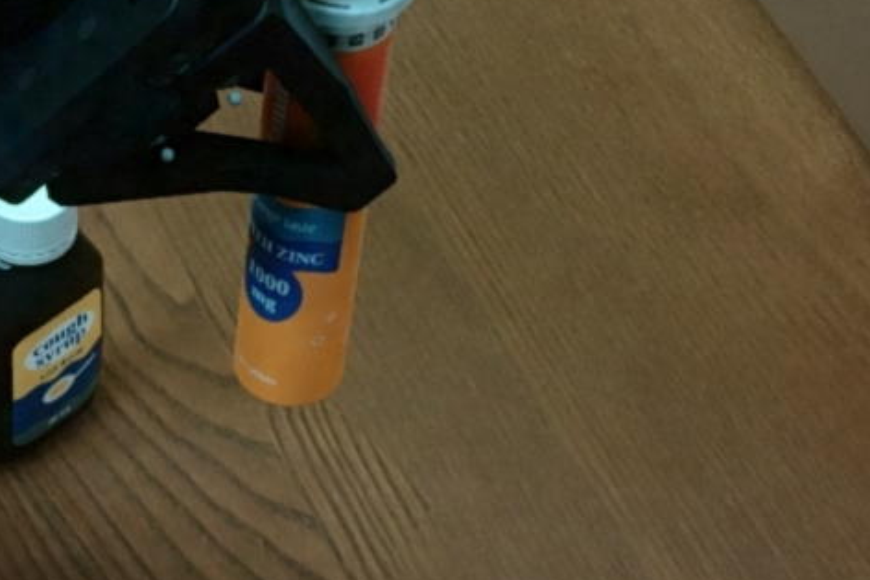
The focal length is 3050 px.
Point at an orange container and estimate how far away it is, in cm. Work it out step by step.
Position in the image: (282, 358)
Endpoints: (241, 296), (351, 308)
Size in pixels = √((351 - 241)² + (308 - 296)²) = 111 px
True size ≈ 2.7 cm
Depth = focal length × true size / size in pixels = 3050 × 2.7 / 111 = 74.2 cm
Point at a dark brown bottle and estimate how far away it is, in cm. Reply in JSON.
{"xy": [28, 336], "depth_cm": 92.5}
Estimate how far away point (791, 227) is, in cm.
107.2
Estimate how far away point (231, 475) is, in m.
0.977
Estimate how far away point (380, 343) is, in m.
1.019
